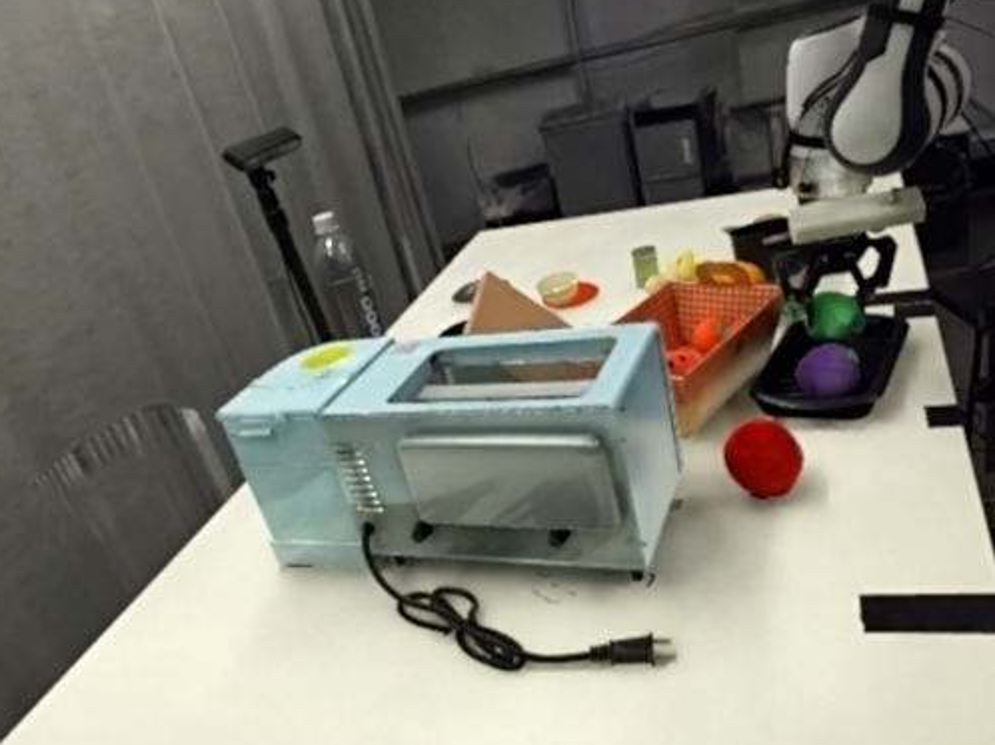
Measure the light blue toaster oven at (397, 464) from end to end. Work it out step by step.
True size ≈ 47.4 cm
Edge pixels: (243, 473), (681, 449)
Size in the image = sqrt((681 - 243)^2 + (473 - 449)^2) = 439 px
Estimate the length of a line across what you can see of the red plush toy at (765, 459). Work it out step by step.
True size ≈ 8.2 cm
Edge pixels: (735, 429), (793, 487)
Size in the image = sqrt((793 - 735)^2 + (487 - 429)^2) = 82 px
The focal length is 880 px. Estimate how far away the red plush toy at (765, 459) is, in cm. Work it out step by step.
Distance = focal length * true size / size in the image = 880 * 8.2 / 82 = 88.0 cm
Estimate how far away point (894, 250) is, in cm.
103.6
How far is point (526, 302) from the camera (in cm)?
138.7
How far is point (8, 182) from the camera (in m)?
1.426
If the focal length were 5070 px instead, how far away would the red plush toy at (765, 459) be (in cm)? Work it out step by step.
Distance = focal length * true size / size in the image = 5070 * 8.2 / 82 = 507.0 cm
